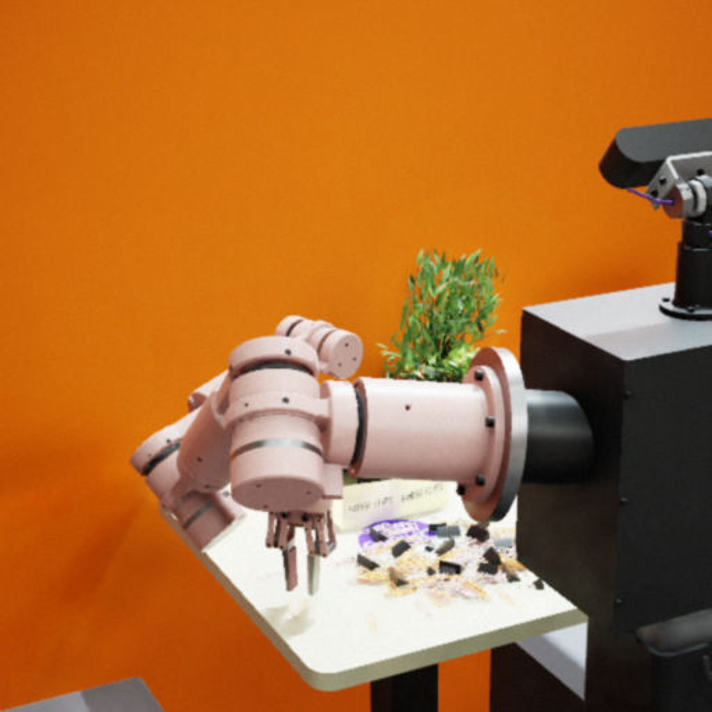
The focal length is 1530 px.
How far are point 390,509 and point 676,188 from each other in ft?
2.949

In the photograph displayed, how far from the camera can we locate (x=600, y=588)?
1.471 metres

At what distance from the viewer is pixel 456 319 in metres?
2.340

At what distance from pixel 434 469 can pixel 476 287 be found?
0.957 m

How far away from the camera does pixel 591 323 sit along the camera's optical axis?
1474 mm

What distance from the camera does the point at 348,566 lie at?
2091 millimetres

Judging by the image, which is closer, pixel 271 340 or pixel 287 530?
pixel 271 340

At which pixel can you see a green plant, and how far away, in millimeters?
(435,365), 2347 millimeters

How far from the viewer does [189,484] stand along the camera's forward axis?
160.7cm

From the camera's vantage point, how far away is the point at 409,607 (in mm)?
1982

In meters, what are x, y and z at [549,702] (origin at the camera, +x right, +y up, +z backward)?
(0.321, -0.575, -2.543)

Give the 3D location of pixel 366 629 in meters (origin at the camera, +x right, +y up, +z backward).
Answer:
(0.013, -0.343, -1.929)

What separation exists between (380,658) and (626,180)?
704mm

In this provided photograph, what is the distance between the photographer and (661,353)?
1388 millimetres

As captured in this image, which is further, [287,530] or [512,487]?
[287,530]

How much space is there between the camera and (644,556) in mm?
1453

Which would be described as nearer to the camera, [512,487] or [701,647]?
[512,487]

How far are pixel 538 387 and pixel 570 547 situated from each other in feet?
0.525
